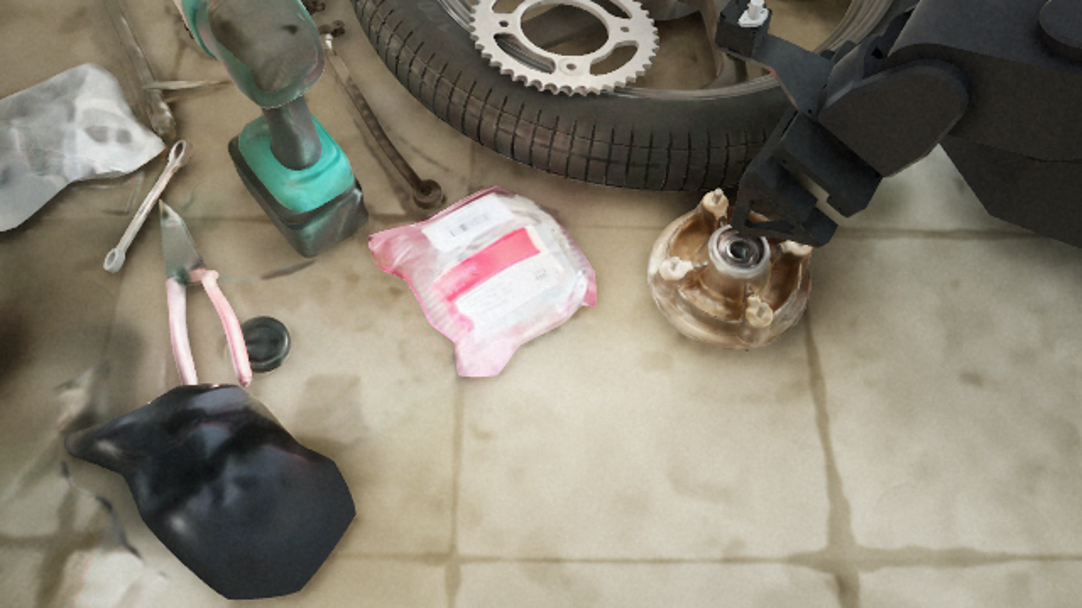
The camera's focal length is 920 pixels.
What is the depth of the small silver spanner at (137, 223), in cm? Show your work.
True size ~ 13.3 cm
Edge pixels: (109, 271), (188, 142)
Apparent size = sqrt((188 - 109)**2 + (271 - 142)**2) = 151 px
Depth = focal length * true size / apparent size = 920 * 13.3 / 151 = 81.0 cm
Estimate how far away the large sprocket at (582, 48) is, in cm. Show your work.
True size ~ 16.0 cm
Edge pixels: (475, 48), (658, 48)
Apparent size = 658 - 475 = 183 px
Depth = focal length * true size / apparent size = 920 * 16.0 / 183 = 80.4 cm
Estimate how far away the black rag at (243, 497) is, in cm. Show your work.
True size ~ 17.6 cm
Edge pixels: (146, 403), (317, 569)
Apparent size = sqrt((317 - 146)**2 + (569 - 403)**2) = 238 px
Depth = focal length * true size / apparent size = 920 * 17.6 / 238 = 68.0 cm
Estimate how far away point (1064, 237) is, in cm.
75.0
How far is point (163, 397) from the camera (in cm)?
68.2
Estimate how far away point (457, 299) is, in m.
0.75
